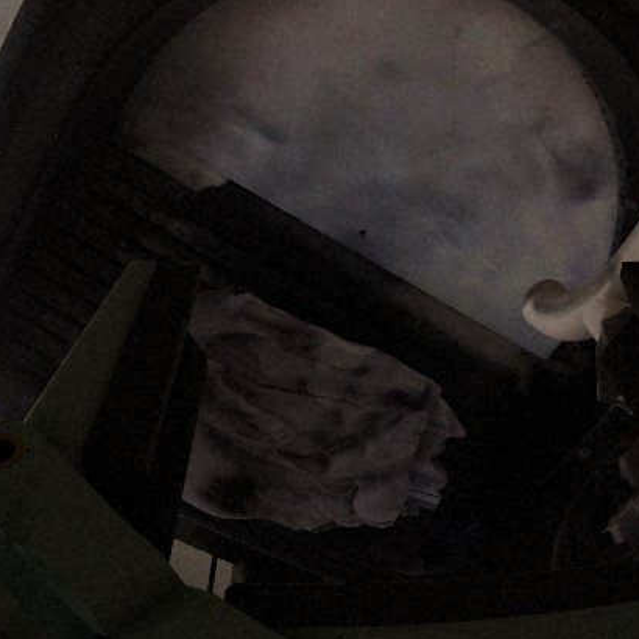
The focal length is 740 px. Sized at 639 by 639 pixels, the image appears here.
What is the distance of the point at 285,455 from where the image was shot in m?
0.552

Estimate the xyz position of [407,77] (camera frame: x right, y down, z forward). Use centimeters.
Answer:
(6.6, -17.8, 52.6)

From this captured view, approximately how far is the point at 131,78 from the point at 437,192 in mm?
250

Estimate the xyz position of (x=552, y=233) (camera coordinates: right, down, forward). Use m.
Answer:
(0.193, -0.068, 0.592)

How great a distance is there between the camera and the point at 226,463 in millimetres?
550

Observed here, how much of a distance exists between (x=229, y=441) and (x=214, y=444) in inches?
0.46

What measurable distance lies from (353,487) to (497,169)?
0.898ft

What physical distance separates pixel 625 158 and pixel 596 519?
15.13 inches

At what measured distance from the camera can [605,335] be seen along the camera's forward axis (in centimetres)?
20.1

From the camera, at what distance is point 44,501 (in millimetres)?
67

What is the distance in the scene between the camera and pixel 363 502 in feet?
1.817

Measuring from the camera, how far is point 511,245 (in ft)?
1.962

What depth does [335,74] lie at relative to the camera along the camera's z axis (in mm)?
525

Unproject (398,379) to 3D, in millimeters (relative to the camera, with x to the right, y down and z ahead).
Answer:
(59, 46, 562)

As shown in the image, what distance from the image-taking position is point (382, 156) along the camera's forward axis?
21.99 inches

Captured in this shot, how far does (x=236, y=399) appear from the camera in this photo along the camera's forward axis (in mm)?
532
